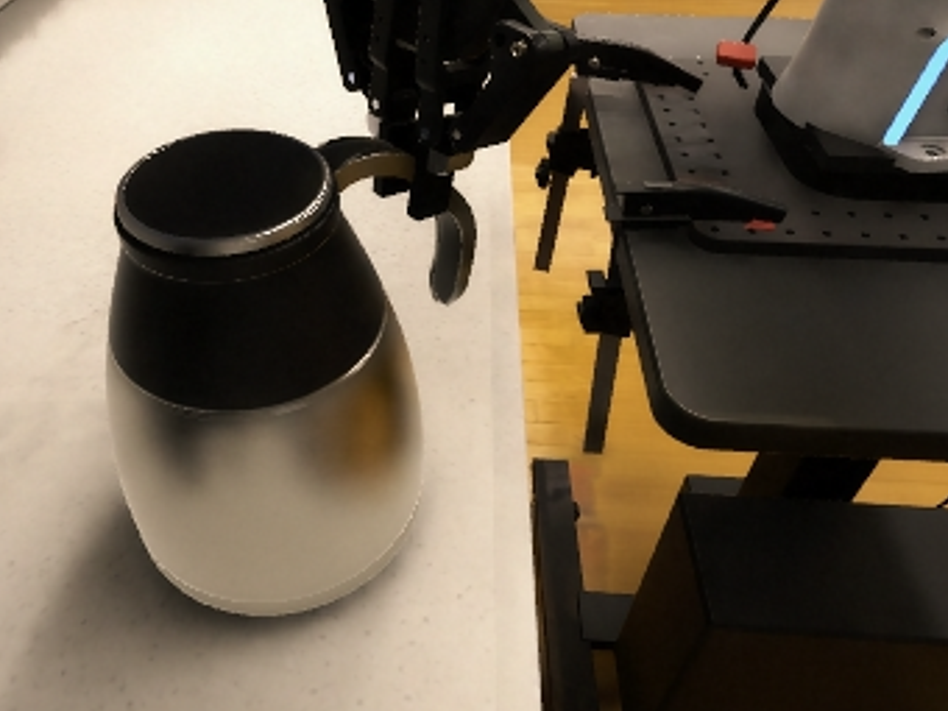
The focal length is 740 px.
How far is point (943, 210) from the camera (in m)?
0.533
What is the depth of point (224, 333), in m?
0.264
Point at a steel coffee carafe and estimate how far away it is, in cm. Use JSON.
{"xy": [319, 486], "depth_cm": 30.3}
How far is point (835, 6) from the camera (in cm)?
52.8
